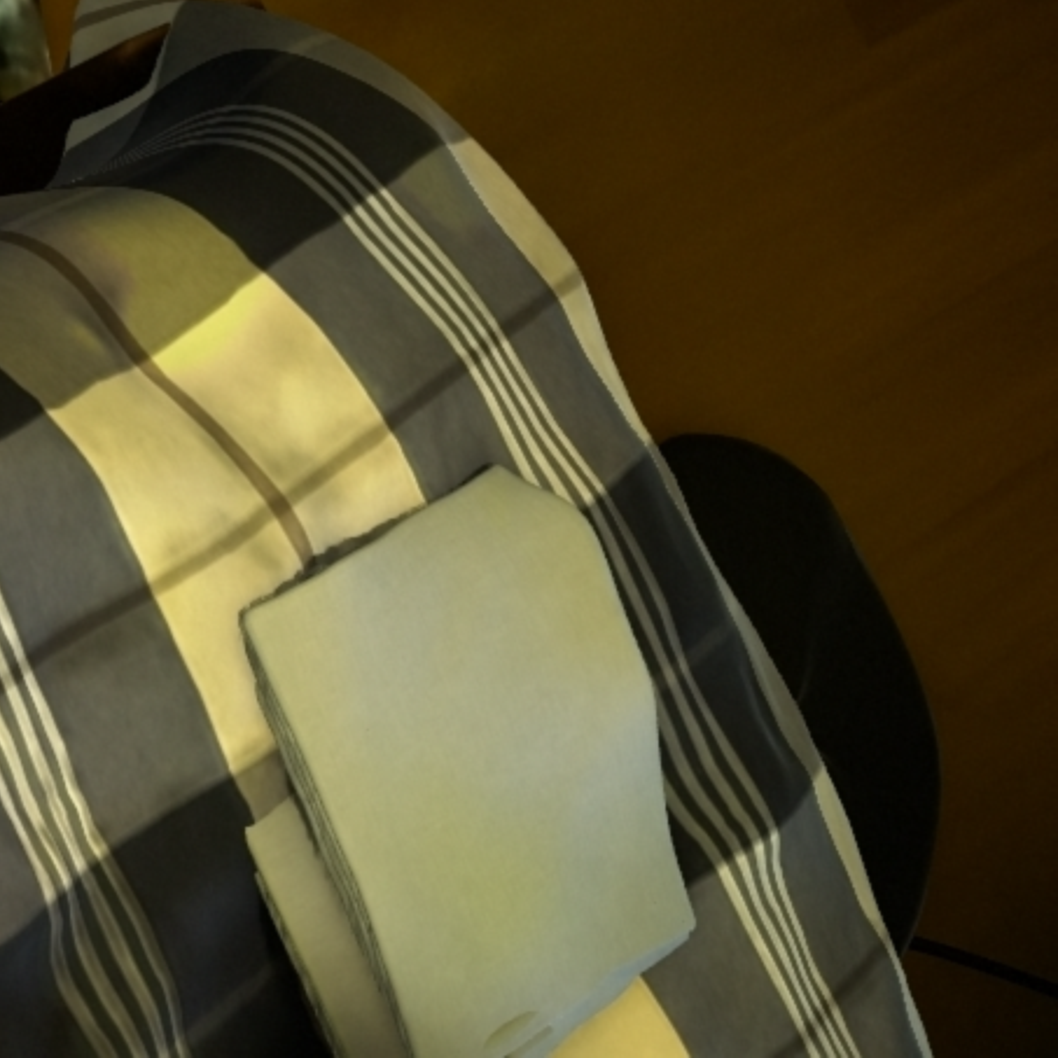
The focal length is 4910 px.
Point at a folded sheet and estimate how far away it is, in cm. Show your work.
Position in the image: (521, 891)
Edge pixels: (390, 528), (591, 1018)
Span in the image = sqrt((591 - 390)^2 + (1018 - 528)^2) = 530 px
Real span: about 20.3 cm
Distance = focal length * real span / span in the image = 4910 * 20.3 / 530 = 188.1 cm
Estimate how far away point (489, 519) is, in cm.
186.1
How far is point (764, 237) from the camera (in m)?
3.068
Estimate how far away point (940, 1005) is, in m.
2.977
